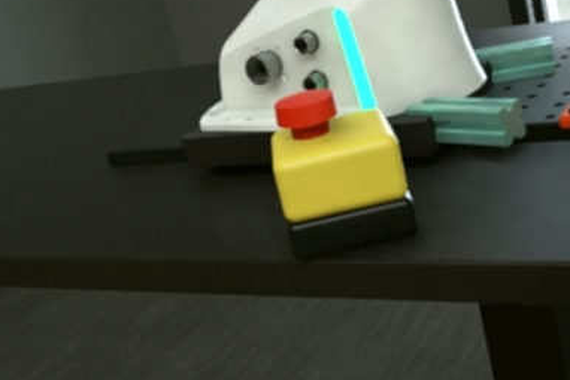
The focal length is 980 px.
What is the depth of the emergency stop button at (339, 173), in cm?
56.9
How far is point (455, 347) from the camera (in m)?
2.110
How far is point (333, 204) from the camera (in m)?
0.556
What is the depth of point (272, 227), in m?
0.632
